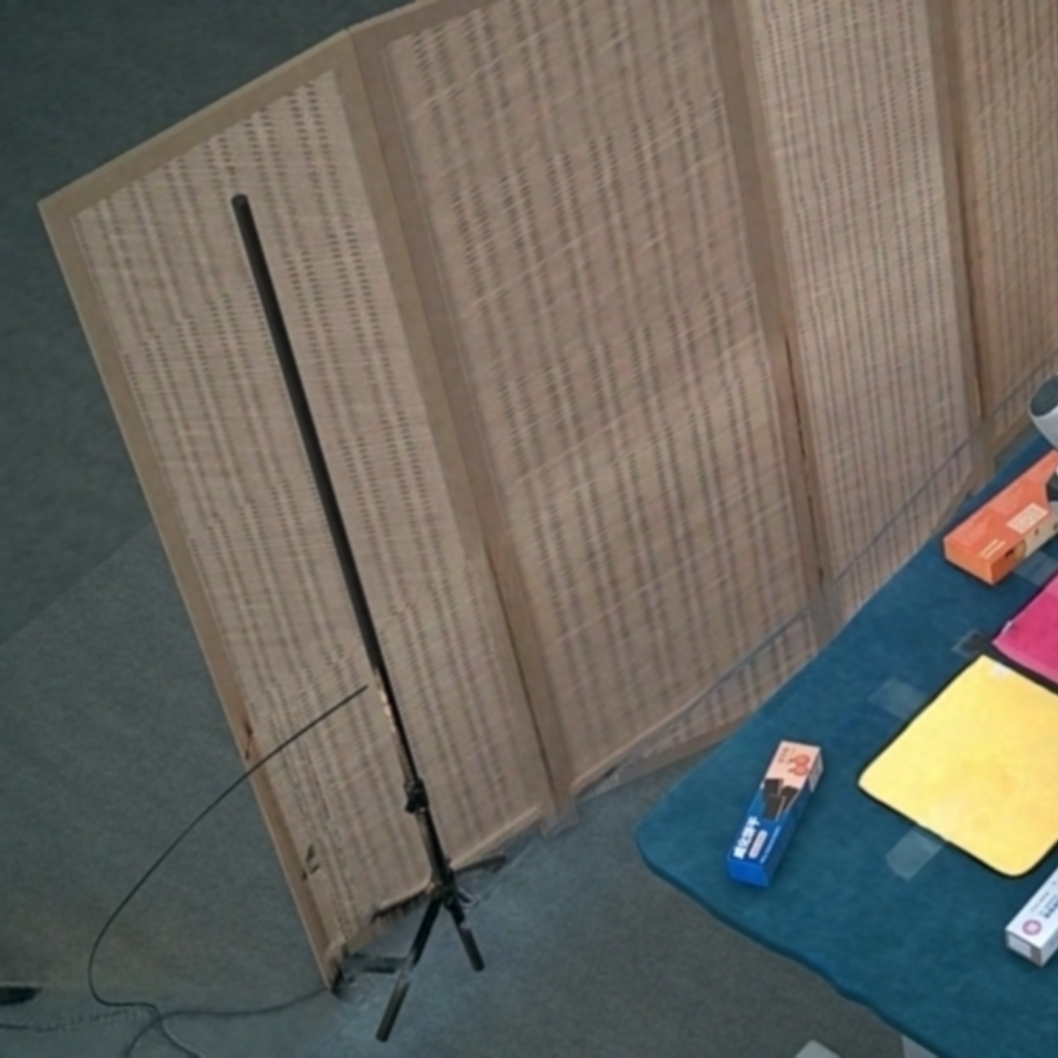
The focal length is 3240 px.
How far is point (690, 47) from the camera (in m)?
4.459
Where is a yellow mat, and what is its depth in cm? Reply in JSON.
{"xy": [1021, 741], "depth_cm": 449.1}
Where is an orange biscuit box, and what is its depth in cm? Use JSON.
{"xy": [989, 536], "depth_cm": 470.5}
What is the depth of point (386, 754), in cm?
504.1
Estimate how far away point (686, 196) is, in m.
4.634
